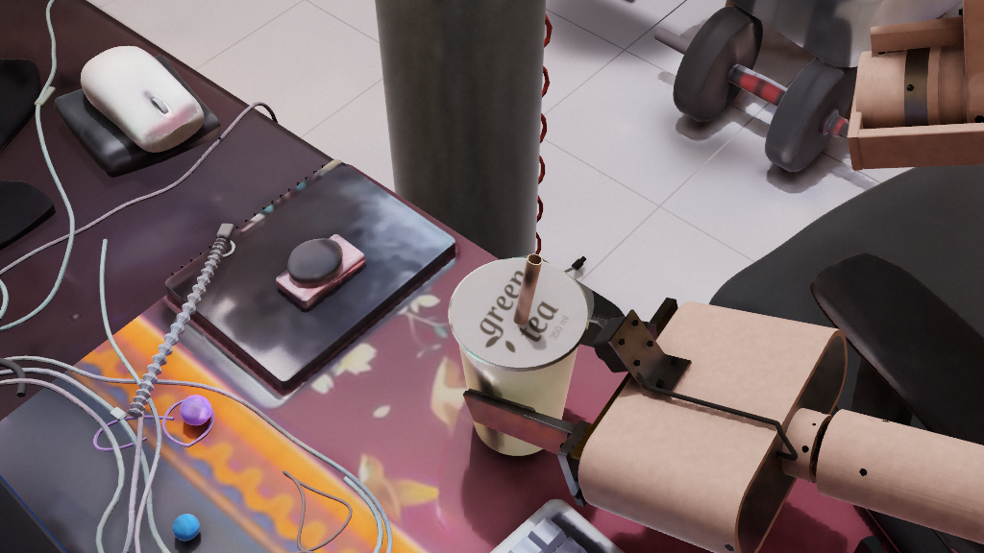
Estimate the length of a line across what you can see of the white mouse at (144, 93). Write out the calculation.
Actual span ≈ 6.1 cm
Edges: (114, 123), (167, 71)
Span in pixels = sqrt((167 - 114)^2 + (123 - 71)^2) = 74 px
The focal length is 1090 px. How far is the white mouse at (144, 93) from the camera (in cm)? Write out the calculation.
Distance from the camera = focal length * actual span / span in pixels = 1090 * 6.1 / 74 = 89.9 cm
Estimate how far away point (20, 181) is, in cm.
87.8
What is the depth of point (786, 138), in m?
1.810
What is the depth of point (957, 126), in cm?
64.5
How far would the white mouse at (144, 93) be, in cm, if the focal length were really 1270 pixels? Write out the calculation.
Distance from the camera = focal length * actual span / span in pixels = 1270 * 6.1 / 74 = 104.7 cm
